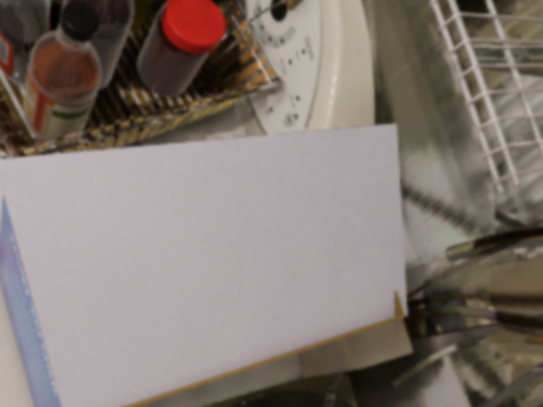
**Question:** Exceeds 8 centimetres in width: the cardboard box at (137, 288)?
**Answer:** yes

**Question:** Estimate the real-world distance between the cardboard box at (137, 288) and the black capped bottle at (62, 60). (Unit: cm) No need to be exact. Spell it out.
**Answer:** twenty-five centimetres

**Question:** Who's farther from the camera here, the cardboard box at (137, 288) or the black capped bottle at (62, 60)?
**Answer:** the black capped bottle

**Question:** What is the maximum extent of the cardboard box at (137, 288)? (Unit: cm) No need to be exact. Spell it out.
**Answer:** thirty-three centimetres

